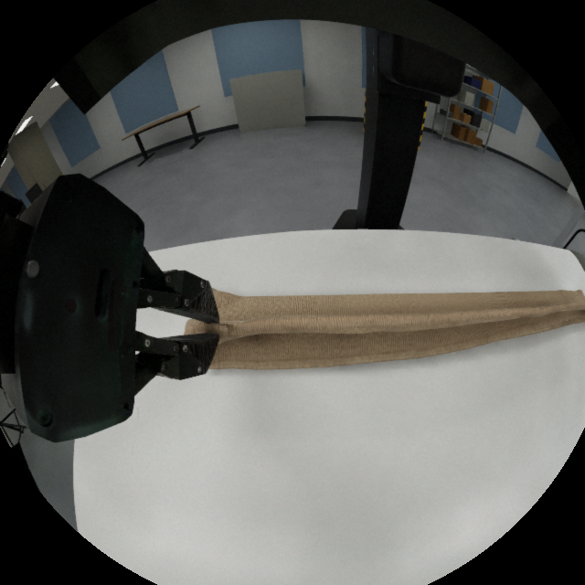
Looking through the camera, the long brown towel at pixel (298, 327) is about 18.7 cm away.
Looking through the camera, the point at (44, 295) is about 3.1 cm away.
Looking through the camera, the point at (264, 358) is about 22.0 cm away.
Looking through the camera, the point at (340, 462) is about 16.0 cm away.
Looking through the camera, the point at (469, 444) is about 14.2 cm away.
